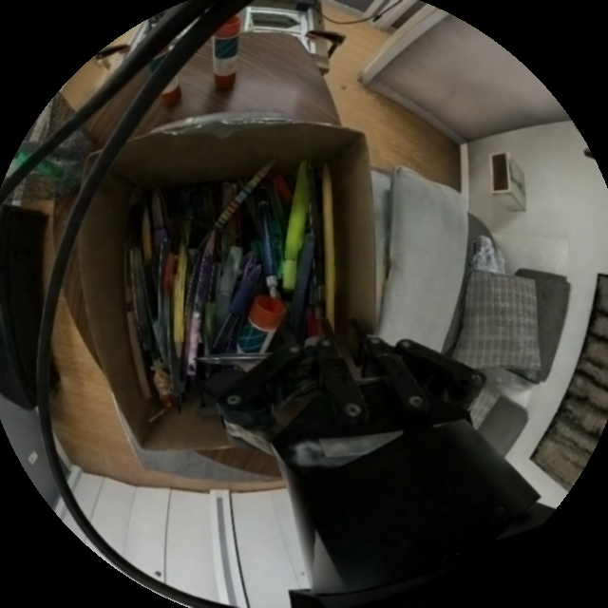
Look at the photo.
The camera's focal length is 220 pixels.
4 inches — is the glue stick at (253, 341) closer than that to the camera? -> no
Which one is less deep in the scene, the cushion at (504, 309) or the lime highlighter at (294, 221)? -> the lime highlighter
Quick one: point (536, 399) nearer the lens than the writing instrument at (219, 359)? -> no
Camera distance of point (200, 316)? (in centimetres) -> 17 centimetres
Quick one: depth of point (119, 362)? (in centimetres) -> 13 centimetres
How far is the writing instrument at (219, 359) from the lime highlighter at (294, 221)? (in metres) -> 0.13 metres
